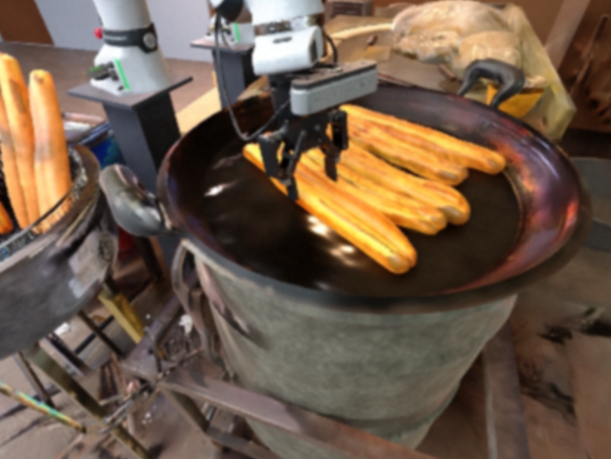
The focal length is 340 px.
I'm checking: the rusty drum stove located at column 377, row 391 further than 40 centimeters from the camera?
Yes.
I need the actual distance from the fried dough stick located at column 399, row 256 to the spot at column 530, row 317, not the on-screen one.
126.5 centimeters.
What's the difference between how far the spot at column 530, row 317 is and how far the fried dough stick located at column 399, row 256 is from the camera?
94.9 centimeters.
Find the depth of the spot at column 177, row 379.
56.7 centimeters.
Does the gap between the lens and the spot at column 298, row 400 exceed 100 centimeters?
No.
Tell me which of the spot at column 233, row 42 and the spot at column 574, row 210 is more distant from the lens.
The spot at column 233, row 42.
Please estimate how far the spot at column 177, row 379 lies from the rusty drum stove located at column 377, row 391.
33.4 centimeters.
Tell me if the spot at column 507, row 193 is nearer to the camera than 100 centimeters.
Yes.
